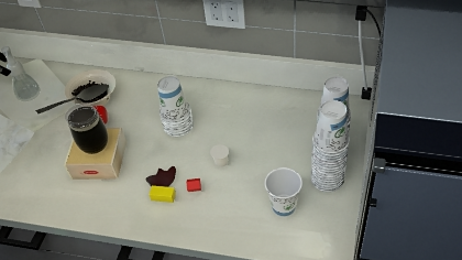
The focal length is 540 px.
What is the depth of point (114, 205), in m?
1.405
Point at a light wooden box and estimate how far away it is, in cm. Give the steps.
Pixel: (98, 163)
Opposite edges: (67, 153), (124, 153)
Apparent size = 124 - 67 = 57 px
Physical size: about 14.7 cm
Distance from the camera = focal length * physical size / apparent size = 540 * 14.7 / 57 = 139.3 cm
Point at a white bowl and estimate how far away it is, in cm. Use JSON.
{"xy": [88, 82], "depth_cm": 167.4}
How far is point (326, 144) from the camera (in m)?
1.278
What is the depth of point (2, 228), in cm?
146.0
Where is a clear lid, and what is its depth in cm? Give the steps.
Pixel: (75, 115)
Opposite edges: (64, 115), (97, 115)
Apparent size = 97 - 64 = 33 px
Physical size: about 8.5 cm
Distance from the camera = focal length * physical size / apparent size = 540 * 8.5 / 33 = 139.1 cm
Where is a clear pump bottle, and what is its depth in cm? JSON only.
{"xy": [25, 86], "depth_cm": 163.0}
